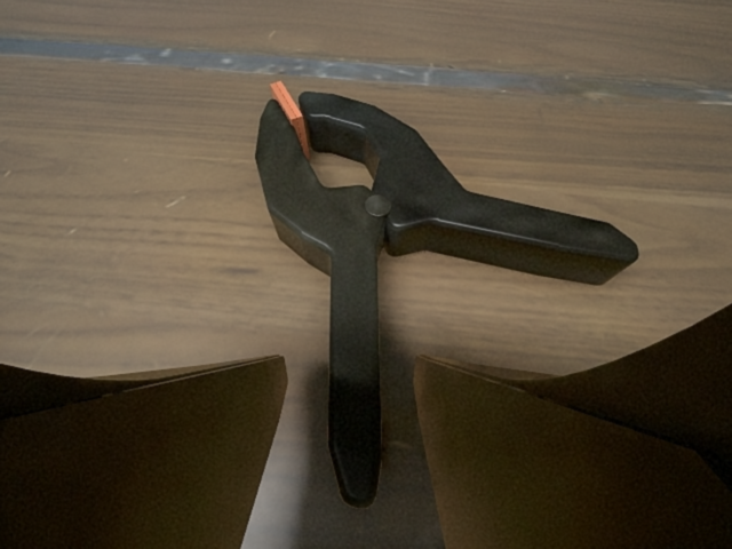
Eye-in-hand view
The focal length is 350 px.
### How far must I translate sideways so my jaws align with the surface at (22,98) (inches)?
7.0 in left

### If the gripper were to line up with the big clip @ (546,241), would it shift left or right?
right

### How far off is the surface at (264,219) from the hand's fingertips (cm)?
~8.0 cm

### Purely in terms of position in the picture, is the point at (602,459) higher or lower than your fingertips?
lower

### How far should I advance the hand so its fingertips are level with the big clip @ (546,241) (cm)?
~3.4 cm

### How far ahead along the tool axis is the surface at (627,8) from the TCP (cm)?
~21.8 cm

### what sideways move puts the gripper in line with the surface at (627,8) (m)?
0.179 m right

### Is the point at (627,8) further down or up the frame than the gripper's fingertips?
up

